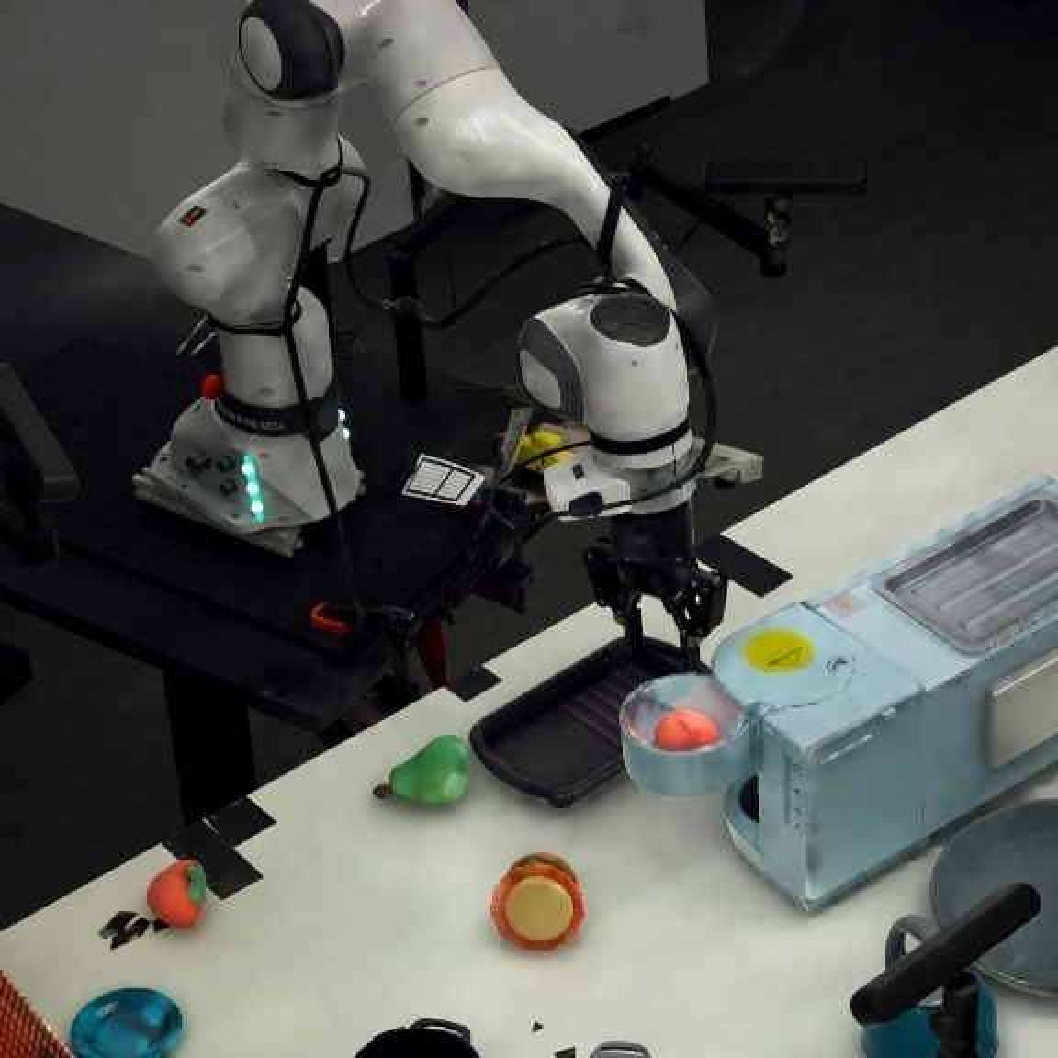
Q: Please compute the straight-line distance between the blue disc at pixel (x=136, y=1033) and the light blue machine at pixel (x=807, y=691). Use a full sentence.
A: The blue disc at pixel (x=136, y=1033) and the light blue machine at pixel (x=807, y=691) sit about 0.7 m from each other.
